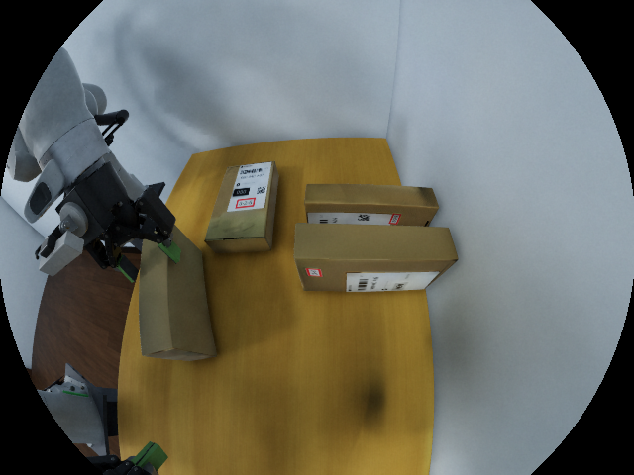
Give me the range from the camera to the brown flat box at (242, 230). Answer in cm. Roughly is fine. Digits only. 36
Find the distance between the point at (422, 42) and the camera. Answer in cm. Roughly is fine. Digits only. 23
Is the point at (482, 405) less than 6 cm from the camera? No
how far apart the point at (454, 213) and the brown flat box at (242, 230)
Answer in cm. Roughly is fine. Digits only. 33
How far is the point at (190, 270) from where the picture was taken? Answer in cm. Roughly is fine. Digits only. 33
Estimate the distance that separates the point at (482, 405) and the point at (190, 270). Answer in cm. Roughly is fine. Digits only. 45
